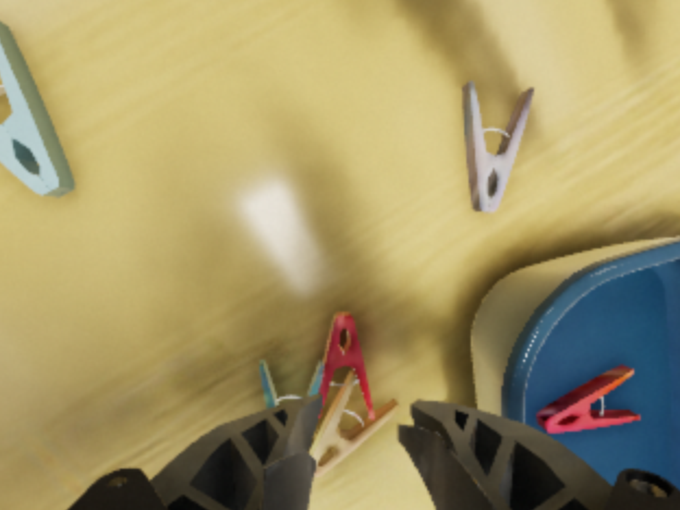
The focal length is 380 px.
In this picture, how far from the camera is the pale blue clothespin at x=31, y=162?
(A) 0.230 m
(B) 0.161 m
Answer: (B) 0.161 m
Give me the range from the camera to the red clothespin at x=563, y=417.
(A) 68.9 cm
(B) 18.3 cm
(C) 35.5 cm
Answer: (B) 18.3 cm
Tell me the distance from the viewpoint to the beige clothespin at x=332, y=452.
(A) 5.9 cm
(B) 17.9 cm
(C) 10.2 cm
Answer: (B) 17.9 cm
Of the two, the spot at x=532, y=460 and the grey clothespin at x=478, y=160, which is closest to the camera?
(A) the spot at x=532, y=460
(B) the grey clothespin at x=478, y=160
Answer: (A) the spot at x=532, y=460
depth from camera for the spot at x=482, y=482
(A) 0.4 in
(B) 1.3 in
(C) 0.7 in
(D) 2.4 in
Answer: (D) 2.4 in
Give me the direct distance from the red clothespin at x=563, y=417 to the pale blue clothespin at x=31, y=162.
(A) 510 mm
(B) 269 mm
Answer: (B) 269 mm
